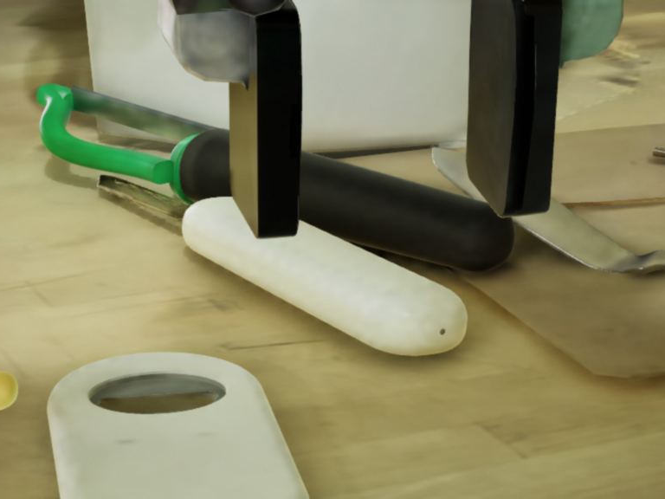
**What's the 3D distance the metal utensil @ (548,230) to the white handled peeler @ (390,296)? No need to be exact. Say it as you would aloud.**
Nine centimetres

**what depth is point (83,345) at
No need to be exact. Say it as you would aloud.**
Fifty centimetres

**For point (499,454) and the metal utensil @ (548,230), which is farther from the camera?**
The metal utensil @ (548,230)

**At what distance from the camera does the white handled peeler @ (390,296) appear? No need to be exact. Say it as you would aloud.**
Forty-nine centimetres

